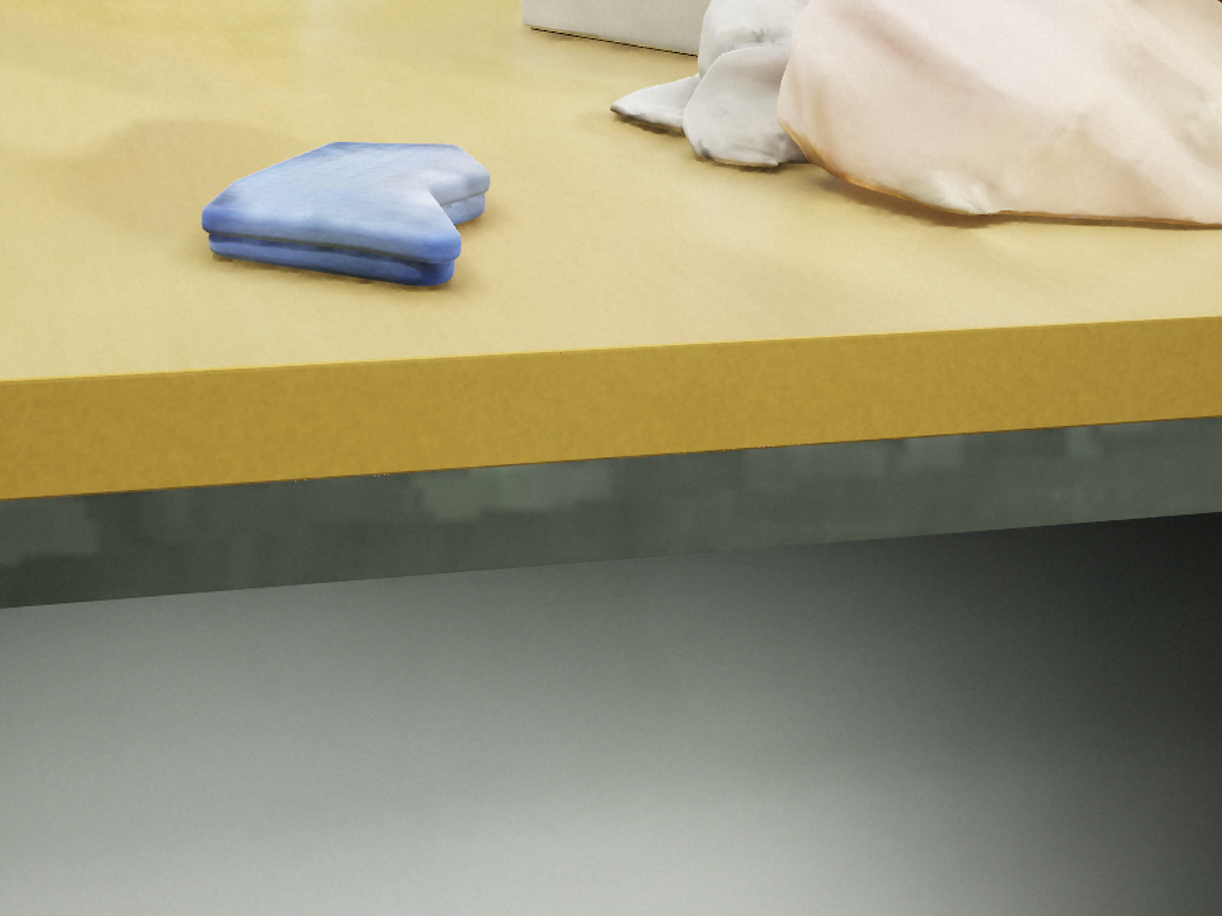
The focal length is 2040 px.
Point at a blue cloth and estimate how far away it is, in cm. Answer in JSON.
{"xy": [402, 189], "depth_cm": 62.4}
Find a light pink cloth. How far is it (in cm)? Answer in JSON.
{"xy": [1062, 70], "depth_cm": 69.8}
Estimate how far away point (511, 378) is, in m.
0.534
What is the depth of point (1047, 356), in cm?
57.7
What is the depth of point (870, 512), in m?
0.604
